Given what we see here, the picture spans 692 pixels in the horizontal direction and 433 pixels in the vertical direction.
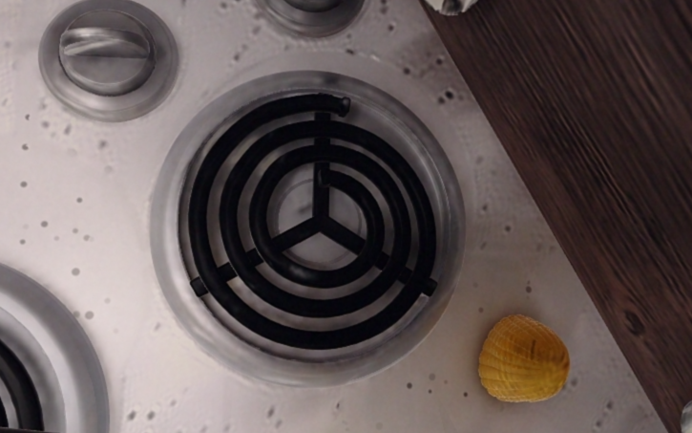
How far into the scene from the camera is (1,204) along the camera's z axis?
0.636 feet

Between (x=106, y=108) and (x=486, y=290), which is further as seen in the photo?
(x=486, y=290)

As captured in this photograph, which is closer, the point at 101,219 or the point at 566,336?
the point at 101,219

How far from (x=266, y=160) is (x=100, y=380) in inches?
4.12

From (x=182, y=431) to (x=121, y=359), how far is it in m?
0.04

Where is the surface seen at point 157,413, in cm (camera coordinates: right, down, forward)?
(-7.2, 7.5, 19.5)

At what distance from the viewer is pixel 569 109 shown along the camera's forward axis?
0.20m

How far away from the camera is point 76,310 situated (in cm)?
19.4

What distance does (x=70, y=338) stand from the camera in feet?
0.60

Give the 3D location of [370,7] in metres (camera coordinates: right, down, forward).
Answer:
(0.012, -0.100, 0.243)

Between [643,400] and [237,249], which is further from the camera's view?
[643,400]

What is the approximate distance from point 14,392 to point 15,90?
0.11 m

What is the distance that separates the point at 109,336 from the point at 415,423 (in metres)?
0.13

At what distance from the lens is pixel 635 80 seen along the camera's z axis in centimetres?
16.9

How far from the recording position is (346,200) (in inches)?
8.65

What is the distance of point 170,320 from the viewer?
20.1 cm

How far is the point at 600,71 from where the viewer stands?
7.04 inches

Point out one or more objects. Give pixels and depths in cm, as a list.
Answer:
- stove knob (119, 51): 19.8 cm
